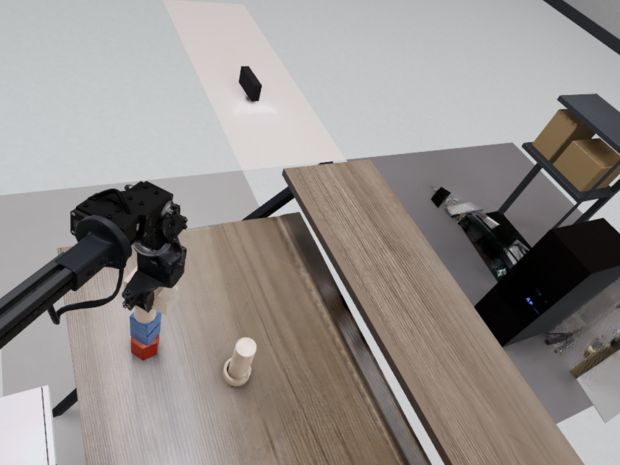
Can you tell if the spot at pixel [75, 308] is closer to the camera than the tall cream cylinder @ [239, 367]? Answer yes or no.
yes
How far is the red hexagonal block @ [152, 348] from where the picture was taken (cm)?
66.5 cm
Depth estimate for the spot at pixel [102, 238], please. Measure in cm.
38.2 cm
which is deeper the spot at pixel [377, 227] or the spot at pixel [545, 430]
the spot at pixel [377, 227]
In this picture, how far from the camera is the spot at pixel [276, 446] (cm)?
64.9 cm
